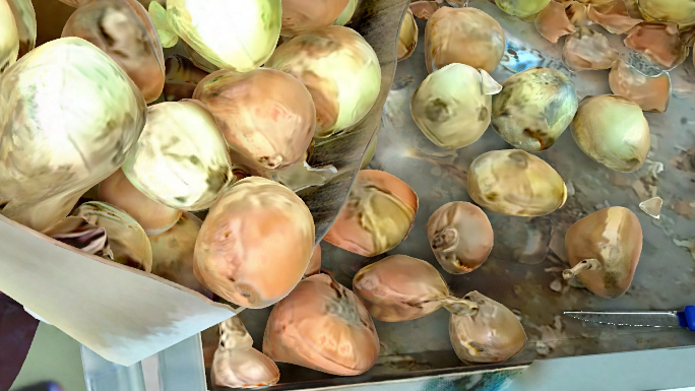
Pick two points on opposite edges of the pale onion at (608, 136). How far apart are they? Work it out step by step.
Physical span ≈ 8.2 cm
Endpoints: (596, 162), (628, 98)
Span in the image = √((628 - 596)² + (162 - 98)²) = 72 px
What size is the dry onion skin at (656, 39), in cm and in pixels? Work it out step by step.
Physical span ≈ 7.1 cm
Endpoints: (640, 22), (680, 63)
Span in the image = √((680 - 640)² + (63 - 22)²) = 57 px
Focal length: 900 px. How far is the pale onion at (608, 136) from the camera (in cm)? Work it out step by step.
Depth = focal length × physical span / span in the image = 900 × 8.2 / 72 = 102.5 cm
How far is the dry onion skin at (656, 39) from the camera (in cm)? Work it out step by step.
Depth = focal length × physical span / span in the image = 900 × 7.1 / 57 = 112.1 cm
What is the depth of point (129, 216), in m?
0.69
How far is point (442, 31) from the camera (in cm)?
103.5
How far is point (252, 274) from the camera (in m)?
0.64
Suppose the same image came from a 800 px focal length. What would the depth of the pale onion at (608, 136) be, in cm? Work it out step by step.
Depth = focal length × physical span / span in the image = 800 × 8.2 / 72 = 91.1 cm
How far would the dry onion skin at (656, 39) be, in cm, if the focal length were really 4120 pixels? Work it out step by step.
Depth = focal length × physical span / span in the image = 4120 × 7.1 / 57 = 513.2 cm
